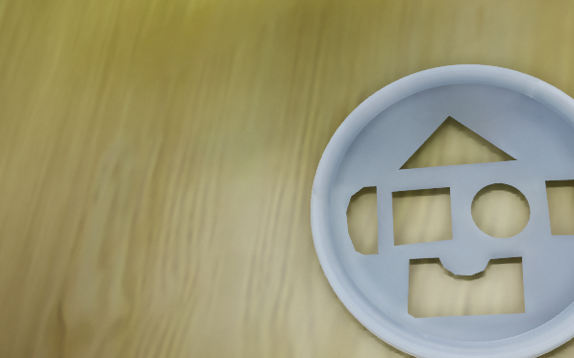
The distance from the shape sorter lid at (400, 116) to the spot at pixel (393, 173) is 0.039 m.
Along the camera's viewing axis, the shape sorter lid at (400, 116) is 0.431 m out.
The spot at pixel (569, 117) sits 0.404 m from the camera.
The distance from the camera to the spot at pixel (557, 332) is 0.359 m.
